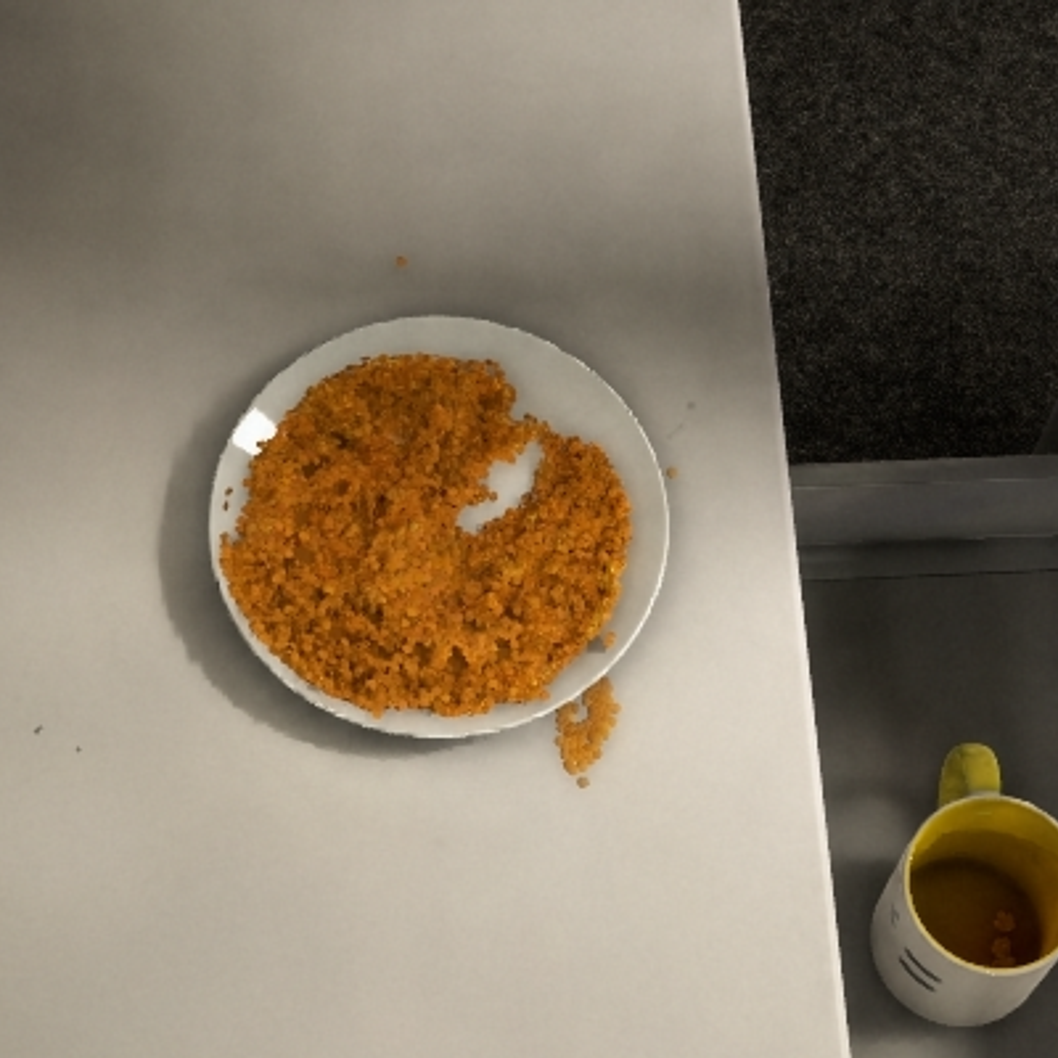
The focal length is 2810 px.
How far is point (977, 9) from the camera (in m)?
2.357
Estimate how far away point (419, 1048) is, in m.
1.092
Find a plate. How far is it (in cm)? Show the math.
Position in the image: (408, 398)
Endpoints: (209, 526), (669, 526)
Apparent size = 669 - 209 = 460 px
Actual size: about 18.8 cm
Depth = focal length * actual size / apparent size = 2810 * 18.8 / 460 = 114.8 cm
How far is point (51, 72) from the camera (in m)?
1.241
